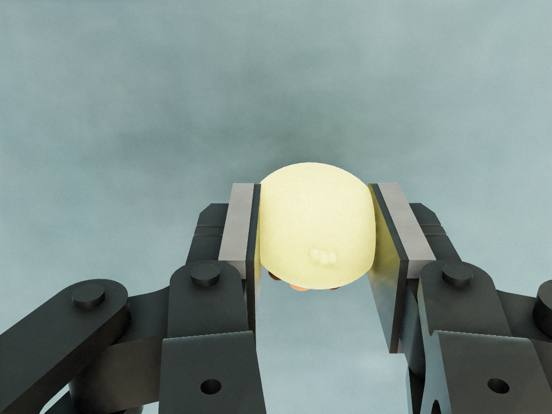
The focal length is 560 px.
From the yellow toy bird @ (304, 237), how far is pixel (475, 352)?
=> 2 inches
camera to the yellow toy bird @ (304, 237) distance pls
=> 5 inches
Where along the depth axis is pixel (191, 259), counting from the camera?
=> 4 inches
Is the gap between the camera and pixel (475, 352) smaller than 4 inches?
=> Yes
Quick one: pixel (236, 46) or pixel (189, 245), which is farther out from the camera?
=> Pixel (189, 245)
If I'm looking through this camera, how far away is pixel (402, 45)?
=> 6 inches
